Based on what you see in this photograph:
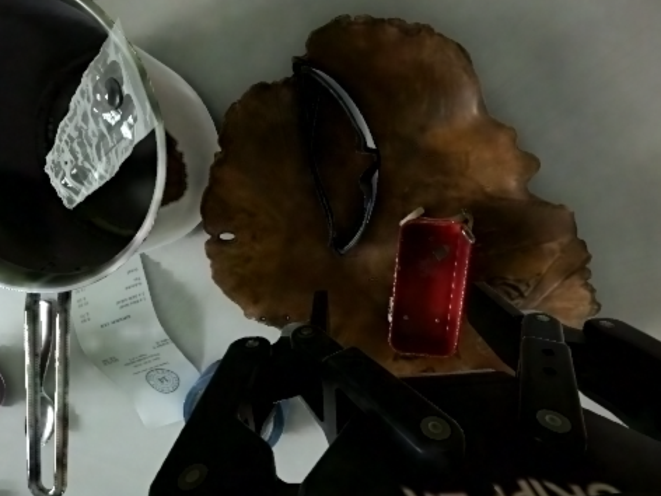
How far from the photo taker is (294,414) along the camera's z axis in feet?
1.052

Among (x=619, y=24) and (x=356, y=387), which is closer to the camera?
(x=356, y=387)

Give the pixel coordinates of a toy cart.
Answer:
[427,314]

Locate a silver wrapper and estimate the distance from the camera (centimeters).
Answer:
[128,118], 16.7 centimeters

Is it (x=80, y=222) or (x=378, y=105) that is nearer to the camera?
(x=378, y=105)

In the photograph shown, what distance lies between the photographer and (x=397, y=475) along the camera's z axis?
6.3 cm

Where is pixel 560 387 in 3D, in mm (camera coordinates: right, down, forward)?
(55, 33, 75)

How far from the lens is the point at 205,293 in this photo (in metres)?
0.302

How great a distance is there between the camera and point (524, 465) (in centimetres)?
6.4

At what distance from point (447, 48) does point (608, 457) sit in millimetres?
226

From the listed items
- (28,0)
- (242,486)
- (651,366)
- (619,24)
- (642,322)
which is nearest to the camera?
(242,486)

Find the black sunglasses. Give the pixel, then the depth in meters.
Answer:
(363, 129), 0.213 meters

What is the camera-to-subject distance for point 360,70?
0.737 ft

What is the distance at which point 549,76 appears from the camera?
0.248 metres

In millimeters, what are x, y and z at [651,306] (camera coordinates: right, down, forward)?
(278, 51, 275)

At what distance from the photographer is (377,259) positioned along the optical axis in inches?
10.87

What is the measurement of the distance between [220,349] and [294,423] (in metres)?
0.106

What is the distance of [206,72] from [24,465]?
461 mm

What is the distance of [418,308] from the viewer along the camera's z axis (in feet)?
0.809

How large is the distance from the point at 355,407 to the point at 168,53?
0.976 ft
